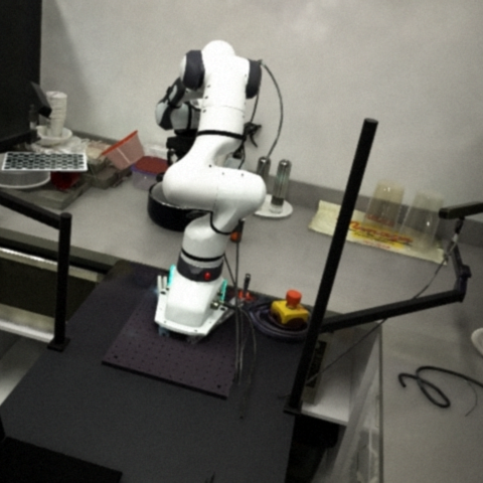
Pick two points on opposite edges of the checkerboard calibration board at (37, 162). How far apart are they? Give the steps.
Real span ~ 29.9 cm
Endpoints: (4, 162), (86, 162)
Span in the image = 86 - 4 = 82 px
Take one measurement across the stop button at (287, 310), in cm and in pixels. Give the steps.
Real span ~ 9.6 cm
Endpoints: (271, 310), (306, 310)
Span in the image = 306 - 271 = 35 px
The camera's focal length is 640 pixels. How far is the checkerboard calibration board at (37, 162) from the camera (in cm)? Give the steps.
Depth = focal length * real span / span in the image = 640 * 29.9 / 82 = 233.4 cm
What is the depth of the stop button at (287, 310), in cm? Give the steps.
Depth = focal length * real span / span in the image = 640 * 9.6 / 35 = 175.5 cm
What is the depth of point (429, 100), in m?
2.37
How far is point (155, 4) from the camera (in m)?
2.47
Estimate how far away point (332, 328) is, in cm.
137.3
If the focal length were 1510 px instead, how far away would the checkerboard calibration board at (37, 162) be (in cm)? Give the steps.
Depth = focal length * real span / span in the image = 1510 * 29.9 / 82 = 550.6 cm
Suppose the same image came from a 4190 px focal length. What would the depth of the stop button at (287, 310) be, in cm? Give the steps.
Depth = focal length * real span / span in the image = 4190 * 9.6 / 35 = 1149.3 cm
